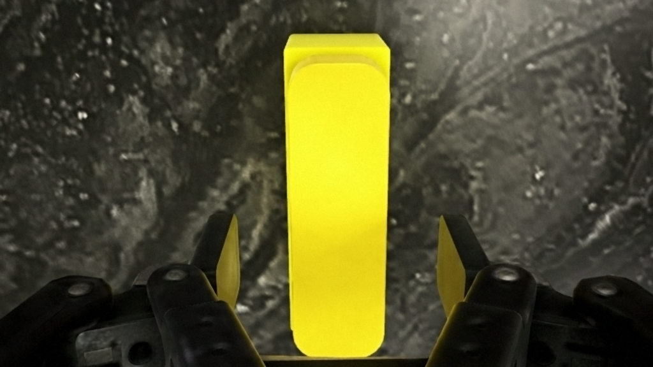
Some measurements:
Prompt: How far forward is point x=99, y=211, measured from the fingertips along where the gripper points (centimeters)? Round it. Number only.
Response: 6

Prompt: how far is the hand from the yellow block at x=345, y=246 at the finger tips
(Unit: centimeters) Round it. Number only.
Response: 1

Prompt: Which one is less far from the gripper tips: point x=616, y=153 or point x=159, y=67?
Response: point x=159, y=67

Prompt: Should the end effector go left or right so it's aligned with point x=99, y=211?
Response: left

